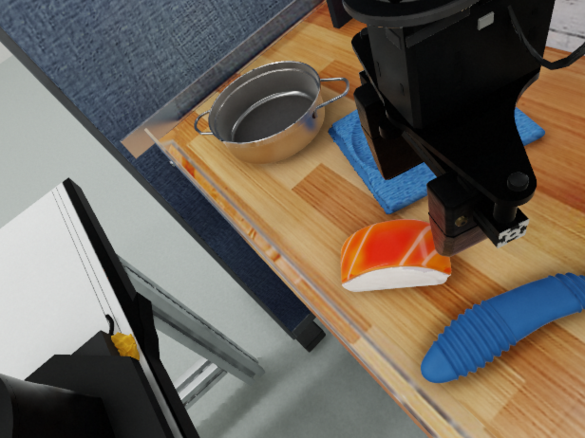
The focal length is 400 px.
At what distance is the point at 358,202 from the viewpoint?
0.28 meters

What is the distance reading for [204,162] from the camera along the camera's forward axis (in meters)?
0.36

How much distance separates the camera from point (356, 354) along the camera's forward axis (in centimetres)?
20.2

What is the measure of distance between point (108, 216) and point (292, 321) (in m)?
0.80

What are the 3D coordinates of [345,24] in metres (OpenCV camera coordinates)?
(0.054, -0.201, 0.416)

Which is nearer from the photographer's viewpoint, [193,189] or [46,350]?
[46,350]

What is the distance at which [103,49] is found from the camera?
0.34 meters

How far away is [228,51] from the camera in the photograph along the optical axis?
16.30 inches

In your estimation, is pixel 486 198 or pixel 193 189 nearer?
pixel 486 198

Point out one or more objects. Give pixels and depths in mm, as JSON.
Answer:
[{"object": "silver metal pot", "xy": [244, 111], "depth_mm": 382}, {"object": "fork", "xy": [580, 292], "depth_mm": 191}]

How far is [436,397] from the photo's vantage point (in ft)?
0.65

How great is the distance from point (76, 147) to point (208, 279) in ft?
3.21

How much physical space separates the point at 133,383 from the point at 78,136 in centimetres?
165.0

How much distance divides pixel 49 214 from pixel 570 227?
1.447 ft

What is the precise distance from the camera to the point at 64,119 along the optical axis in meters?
1.76

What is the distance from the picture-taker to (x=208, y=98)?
16.54 inches

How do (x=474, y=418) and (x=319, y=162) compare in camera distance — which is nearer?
(x=474, y=418)

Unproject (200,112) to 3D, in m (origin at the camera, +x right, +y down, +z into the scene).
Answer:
(-0.094, -0.109, 0.413)
